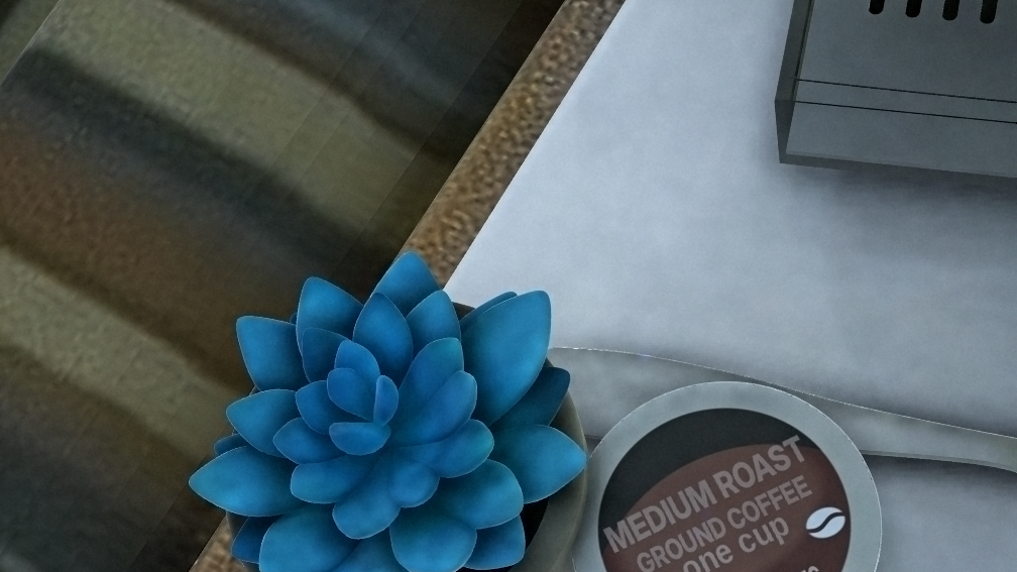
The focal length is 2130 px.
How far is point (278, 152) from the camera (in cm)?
49.3
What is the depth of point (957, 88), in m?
0.371
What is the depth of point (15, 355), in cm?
48.7
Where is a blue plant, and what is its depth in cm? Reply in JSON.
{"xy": [375, 494], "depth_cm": 32.6}
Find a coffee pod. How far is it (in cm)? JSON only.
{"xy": [694, 500], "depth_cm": 34.3}
